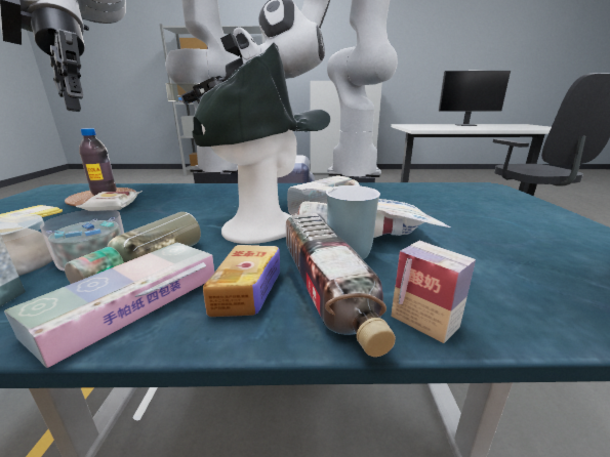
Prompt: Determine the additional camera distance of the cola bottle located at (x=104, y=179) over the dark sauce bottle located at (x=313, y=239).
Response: 37.5 cm.

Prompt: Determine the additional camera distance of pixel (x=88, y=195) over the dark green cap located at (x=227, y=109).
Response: 33.0 cm.

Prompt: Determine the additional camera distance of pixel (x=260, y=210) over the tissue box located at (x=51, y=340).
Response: 27.1 cm.

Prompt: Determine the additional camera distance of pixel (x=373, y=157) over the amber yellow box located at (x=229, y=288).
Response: 68.5 cm.

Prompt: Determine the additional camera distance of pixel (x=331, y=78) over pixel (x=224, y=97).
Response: 52.2 cm.

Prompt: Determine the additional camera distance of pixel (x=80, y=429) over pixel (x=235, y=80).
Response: 35.8 cm.

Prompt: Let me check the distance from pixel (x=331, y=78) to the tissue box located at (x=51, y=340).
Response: 98.9 cm.

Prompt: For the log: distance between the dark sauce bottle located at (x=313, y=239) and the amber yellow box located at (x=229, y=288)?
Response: 12.5 cm.

